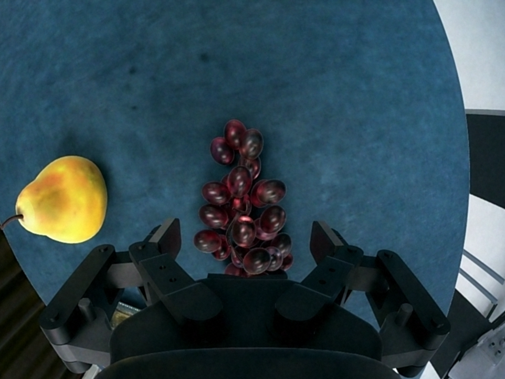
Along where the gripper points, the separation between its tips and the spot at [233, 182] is 0.01 m.
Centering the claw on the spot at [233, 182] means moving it 0.01 m left and 0.03 m up.
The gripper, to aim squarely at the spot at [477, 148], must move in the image up.
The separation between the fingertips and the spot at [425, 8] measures 0.29 m.
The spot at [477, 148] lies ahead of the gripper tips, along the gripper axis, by 0.11 m.
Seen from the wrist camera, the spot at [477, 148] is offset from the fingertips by 0.38 m right.
